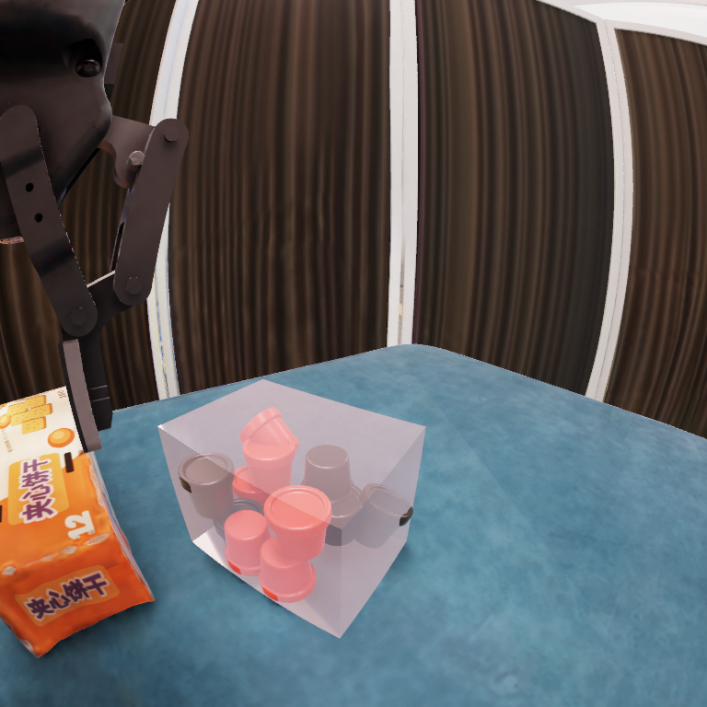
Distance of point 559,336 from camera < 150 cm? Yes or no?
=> Yes.
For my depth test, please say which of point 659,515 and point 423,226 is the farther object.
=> I'd go with point 423,226.
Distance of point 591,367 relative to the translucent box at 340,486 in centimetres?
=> Best guess: 99.0 cm.
